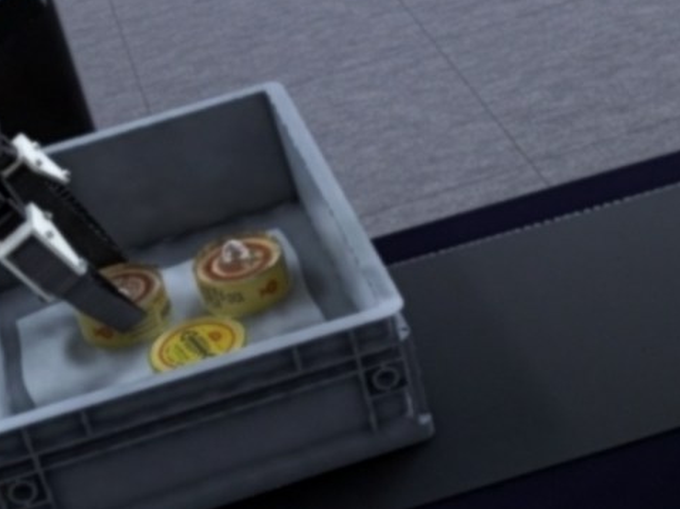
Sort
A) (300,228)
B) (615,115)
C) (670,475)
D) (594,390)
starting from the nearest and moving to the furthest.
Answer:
(670,475)
(594,390)
(300,228)
(615,115)

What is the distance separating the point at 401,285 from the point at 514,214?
126 millimetres

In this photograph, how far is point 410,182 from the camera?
2.940 meters

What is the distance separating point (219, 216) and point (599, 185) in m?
0.328

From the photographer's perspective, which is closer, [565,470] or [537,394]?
[565,470]

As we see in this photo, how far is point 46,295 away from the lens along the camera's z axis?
3.970ft

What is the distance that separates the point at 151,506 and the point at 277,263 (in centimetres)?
26.4

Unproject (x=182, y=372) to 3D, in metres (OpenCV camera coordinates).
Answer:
(-0.101, 0.075, 1.063)

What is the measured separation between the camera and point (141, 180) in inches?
55.44

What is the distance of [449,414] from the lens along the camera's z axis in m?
1.150

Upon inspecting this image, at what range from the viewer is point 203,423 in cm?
109.2

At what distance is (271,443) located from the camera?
3.652ft

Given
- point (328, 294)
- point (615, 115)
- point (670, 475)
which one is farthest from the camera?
point (615, 115)

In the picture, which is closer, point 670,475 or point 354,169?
point 670,475

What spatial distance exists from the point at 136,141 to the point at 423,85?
1.911 metres

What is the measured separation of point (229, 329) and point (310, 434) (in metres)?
0.145

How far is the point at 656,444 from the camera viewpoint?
3.546ft

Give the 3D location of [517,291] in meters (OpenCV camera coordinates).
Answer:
(0.135, 0.028, 1.262)

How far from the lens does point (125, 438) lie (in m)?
1.075

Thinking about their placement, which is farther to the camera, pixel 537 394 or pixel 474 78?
pixel 474 78

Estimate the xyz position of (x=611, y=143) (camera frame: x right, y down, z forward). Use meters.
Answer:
(0.475, -0.194, 2.905)

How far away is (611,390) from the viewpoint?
1.135m

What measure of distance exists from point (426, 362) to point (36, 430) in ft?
0.979
